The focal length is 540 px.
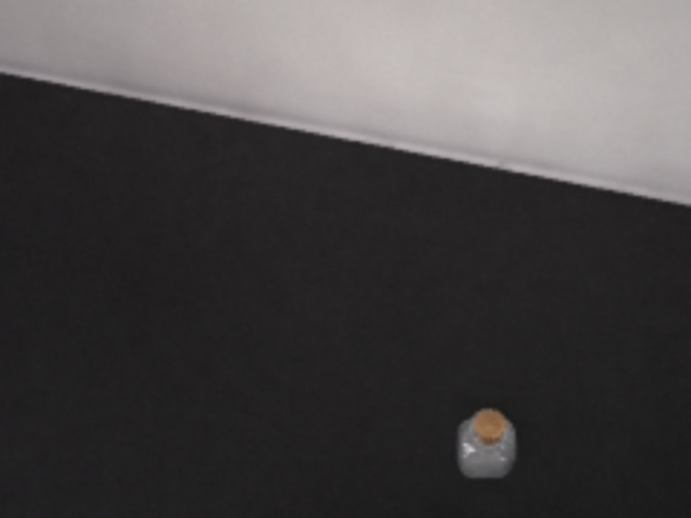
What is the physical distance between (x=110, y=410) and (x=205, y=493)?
4.6 centimetres

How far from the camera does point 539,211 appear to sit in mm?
205

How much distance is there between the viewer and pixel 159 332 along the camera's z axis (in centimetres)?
19.6

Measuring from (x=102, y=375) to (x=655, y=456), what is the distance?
17.8 centimetres

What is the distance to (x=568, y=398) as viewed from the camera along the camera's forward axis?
154mm

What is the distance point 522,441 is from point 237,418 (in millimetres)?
89

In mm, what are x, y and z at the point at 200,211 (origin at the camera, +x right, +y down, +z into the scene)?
(-55, -15, 232)

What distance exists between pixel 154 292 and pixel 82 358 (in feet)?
0.108

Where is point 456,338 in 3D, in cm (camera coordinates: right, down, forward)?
(3.8, 2.8, 17.5)

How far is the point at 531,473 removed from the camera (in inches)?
5.56

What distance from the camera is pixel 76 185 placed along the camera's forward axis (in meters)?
0.252

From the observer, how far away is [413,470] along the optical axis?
14.8 cm

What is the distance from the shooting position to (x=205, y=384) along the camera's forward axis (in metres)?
0.179

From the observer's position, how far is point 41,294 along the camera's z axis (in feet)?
0.706
